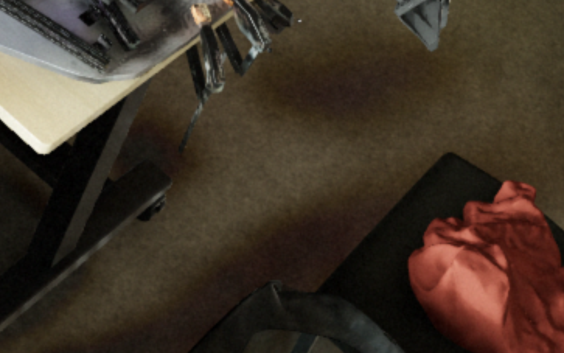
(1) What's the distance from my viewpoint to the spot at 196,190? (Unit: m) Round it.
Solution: Maybe 4.9 metres.
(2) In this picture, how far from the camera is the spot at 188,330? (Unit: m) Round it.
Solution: I'd say 4.7 metres.
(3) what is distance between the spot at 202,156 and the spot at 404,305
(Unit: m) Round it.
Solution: I'd say 0.8 metres.
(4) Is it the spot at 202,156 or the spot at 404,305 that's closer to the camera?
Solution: Looks like the spot at 404,305.
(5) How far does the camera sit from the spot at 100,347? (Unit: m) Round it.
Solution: It's roughly 4.6 metres from the lens.
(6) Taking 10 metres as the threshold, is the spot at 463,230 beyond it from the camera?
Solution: nope
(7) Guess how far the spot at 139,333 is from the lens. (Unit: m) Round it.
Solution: 4.7 metres from the camera.
